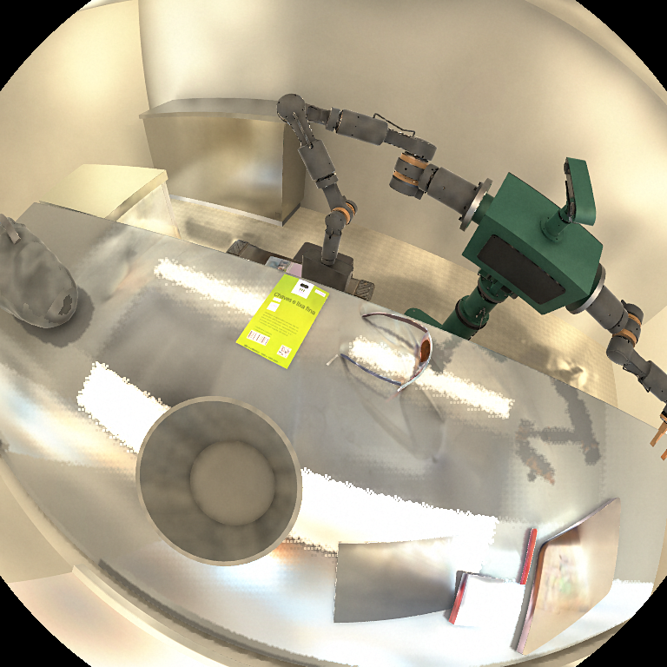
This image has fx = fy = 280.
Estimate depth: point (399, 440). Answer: around 0.471 m
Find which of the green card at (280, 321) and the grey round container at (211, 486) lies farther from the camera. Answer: the green card
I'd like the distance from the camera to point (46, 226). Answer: around 0.630 m
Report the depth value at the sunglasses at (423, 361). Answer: around 0.535 m
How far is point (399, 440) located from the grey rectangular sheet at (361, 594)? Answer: around 0.288 m
